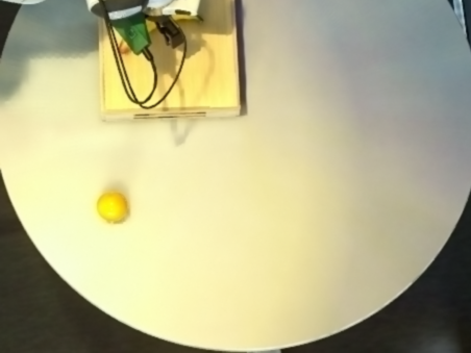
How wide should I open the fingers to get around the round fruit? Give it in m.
0.06
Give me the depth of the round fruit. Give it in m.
3.76
